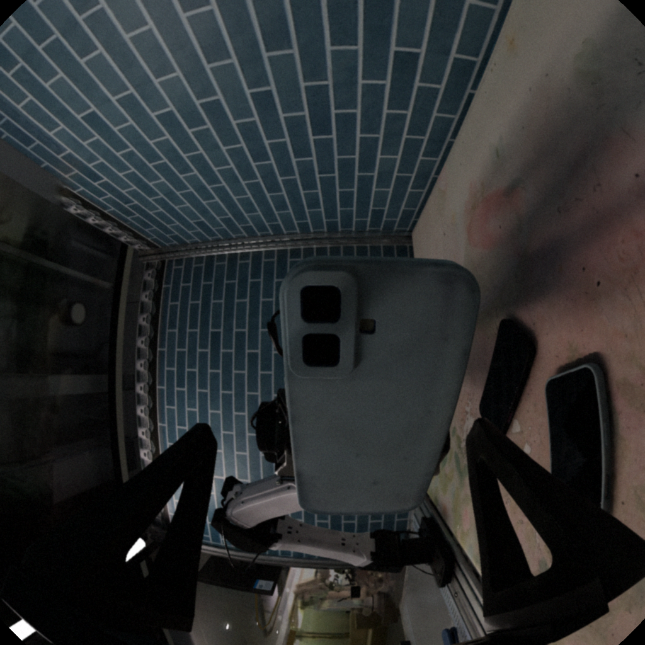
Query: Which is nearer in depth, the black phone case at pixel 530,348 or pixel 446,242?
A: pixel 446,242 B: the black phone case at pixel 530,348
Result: B
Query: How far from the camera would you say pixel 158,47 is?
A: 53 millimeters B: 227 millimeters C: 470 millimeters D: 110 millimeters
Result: B
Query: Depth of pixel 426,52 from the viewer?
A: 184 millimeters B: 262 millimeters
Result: B
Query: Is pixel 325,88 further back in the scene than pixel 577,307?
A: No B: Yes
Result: B
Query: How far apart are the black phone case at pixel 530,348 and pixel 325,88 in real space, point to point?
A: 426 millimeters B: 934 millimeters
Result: A
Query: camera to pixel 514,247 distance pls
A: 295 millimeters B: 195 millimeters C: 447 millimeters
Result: A
